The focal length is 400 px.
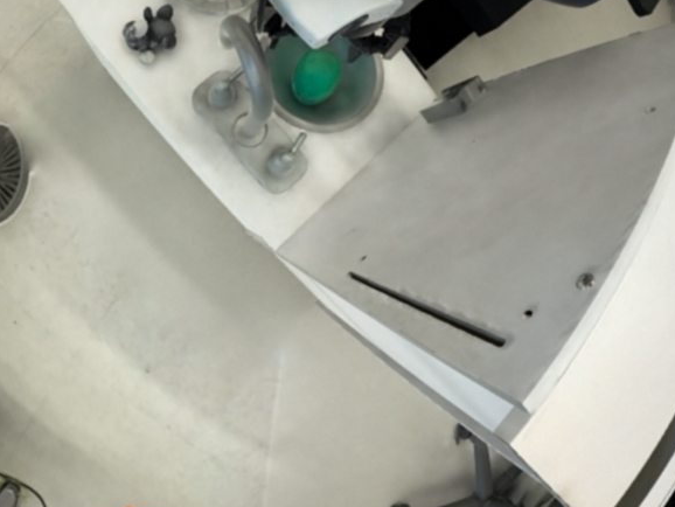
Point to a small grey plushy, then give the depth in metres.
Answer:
(137,32), 0.337 metres

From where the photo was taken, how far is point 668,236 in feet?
0.41

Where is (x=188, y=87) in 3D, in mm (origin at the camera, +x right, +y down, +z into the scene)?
(-170, -186, 401)

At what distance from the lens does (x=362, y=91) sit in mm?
493

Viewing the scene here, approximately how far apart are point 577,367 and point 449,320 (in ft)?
0.20

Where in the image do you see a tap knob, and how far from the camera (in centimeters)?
(282, 166), 39.9 centimeters

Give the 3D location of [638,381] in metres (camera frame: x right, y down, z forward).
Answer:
(0.127, 0.056, 0.129)

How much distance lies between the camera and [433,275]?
0.19 m

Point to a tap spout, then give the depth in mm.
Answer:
[236, 32], 265 mm

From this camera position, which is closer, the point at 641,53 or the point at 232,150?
the point at 641,53

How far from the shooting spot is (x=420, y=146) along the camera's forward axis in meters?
0.38

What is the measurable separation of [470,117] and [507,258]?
22.9 centimetres

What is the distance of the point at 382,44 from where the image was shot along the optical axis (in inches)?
14.79

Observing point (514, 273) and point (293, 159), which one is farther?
point (293, 159)

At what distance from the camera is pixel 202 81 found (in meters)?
0.41

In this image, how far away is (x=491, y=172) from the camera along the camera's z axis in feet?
0.74

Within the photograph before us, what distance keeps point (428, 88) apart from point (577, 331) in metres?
0.47

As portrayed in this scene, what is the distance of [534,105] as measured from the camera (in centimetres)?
25.3

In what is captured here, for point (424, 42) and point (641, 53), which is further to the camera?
point (424, 42)

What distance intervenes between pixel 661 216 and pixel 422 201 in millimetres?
165

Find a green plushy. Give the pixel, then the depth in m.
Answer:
(318, 77), 0.447 m
